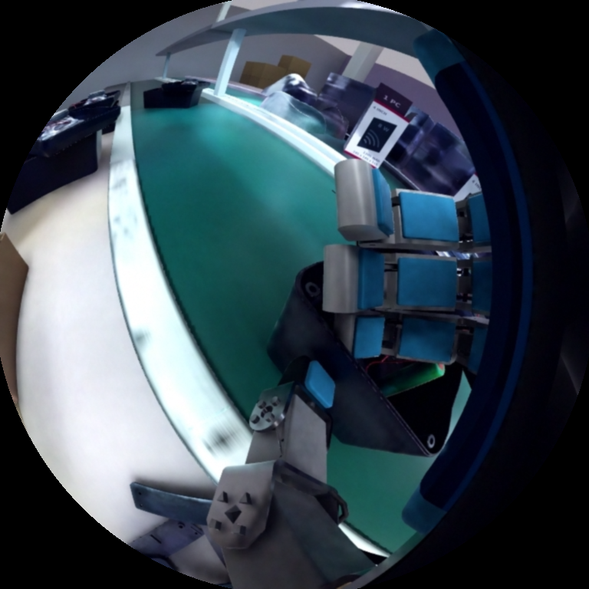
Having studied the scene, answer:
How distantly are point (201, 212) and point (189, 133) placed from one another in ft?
1.23

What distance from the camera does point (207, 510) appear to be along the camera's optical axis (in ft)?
0.26

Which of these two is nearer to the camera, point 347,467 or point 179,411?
point 179,411

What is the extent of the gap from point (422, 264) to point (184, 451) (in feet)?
0.66

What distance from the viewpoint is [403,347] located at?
0.10 m

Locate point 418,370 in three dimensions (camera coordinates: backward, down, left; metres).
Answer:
(-0.133, 0.059, -0.095)

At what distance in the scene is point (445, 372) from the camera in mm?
145

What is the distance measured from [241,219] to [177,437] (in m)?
0.26

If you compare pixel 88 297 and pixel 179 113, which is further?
pixel 179 113

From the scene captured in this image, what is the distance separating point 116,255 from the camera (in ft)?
0.48

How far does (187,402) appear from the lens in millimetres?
119

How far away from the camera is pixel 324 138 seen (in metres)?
0.73

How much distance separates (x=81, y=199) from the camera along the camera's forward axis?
17.4 centimetres

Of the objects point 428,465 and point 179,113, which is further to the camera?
point 179,113

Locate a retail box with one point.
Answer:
[370,133]

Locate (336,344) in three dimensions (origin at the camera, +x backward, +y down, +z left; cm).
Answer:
(-9.4, 2.4, -2.0)

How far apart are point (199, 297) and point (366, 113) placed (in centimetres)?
83.8

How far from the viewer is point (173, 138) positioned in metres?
0.35
